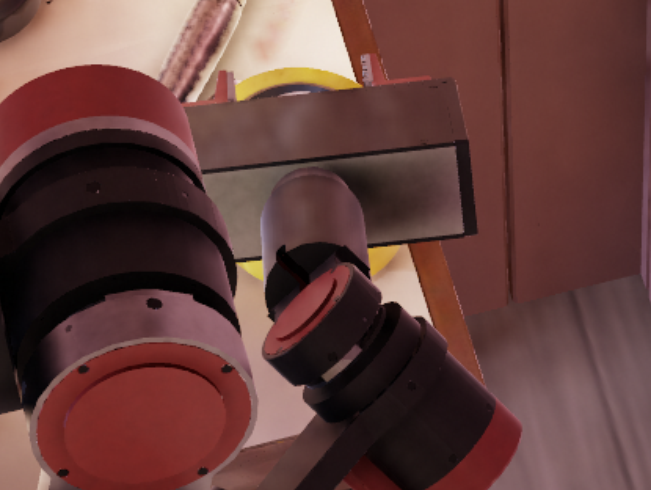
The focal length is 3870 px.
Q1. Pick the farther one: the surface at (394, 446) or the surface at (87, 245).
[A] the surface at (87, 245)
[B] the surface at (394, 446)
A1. [B]

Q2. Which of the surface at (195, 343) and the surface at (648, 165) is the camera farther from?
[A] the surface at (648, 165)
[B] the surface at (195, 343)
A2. [A]

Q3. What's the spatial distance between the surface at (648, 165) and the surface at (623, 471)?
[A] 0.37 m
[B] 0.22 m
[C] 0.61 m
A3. [B]

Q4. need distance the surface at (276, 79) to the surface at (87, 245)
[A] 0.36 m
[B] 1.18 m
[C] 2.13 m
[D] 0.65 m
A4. [D]

